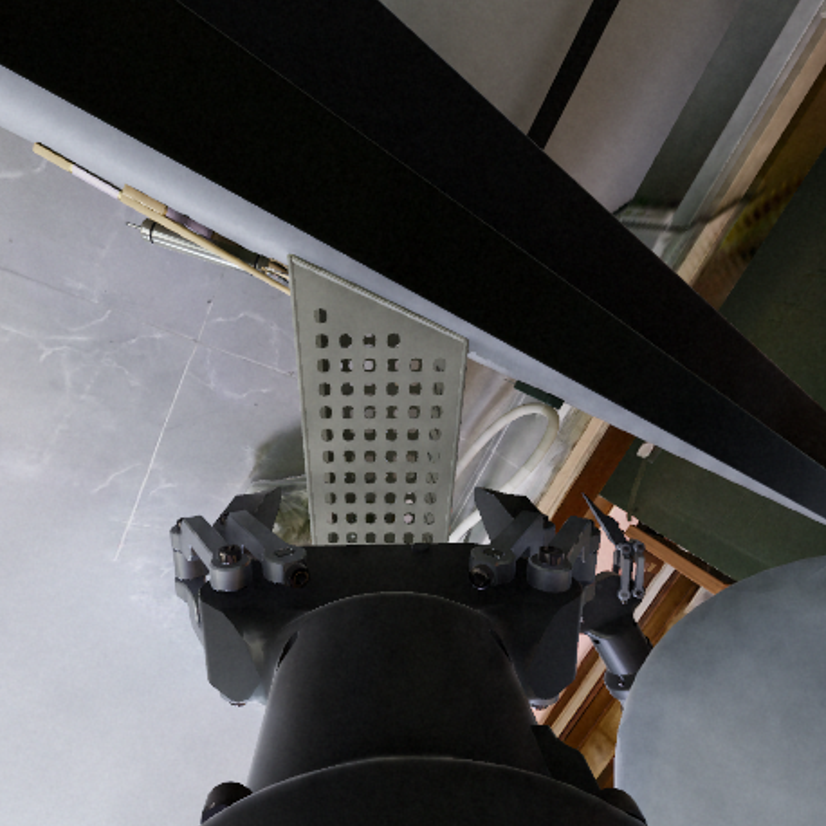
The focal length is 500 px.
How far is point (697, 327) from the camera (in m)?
0.200
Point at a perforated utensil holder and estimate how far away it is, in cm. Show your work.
Position in the image: (345, 303)
Edges: (299, 404), (463, 390)
Size in pixels = √((463 − 299)² + (404 − 390)²) = 165 px
Physical size ≈ 7.1 cm
Distance = focal length × physical size / size in pixels = 500 × 7.1 / 165 = 21.5 cm
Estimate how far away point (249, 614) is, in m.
0.113
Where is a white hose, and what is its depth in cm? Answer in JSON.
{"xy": [543, 408], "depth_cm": 78.4}
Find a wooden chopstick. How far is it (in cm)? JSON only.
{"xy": [73, 170], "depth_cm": 36.5}
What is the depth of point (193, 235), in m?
0.373
